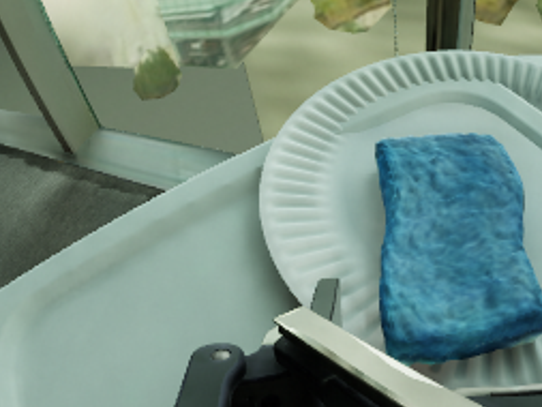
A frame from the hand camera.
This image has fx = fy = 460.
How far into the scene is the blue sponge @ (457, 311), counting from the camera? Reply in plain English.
The picture puts the blue sponge @ (457, 311) at a depth of 14.7 cm.
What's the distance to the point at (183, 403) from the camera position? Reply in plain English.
The scene depth at the point at (183, 403) is 9.0 cm.
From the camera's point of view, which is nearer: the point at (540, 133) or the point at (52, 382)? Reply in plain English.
Comparing how far the point at (540, 133) and the point at (52, 382) are from the camera, the nearer is the point at (52, 382).
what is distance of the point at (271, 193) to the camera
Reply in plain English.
Looking through the camera, the point at (271, 193) is about 22.2 cm away.
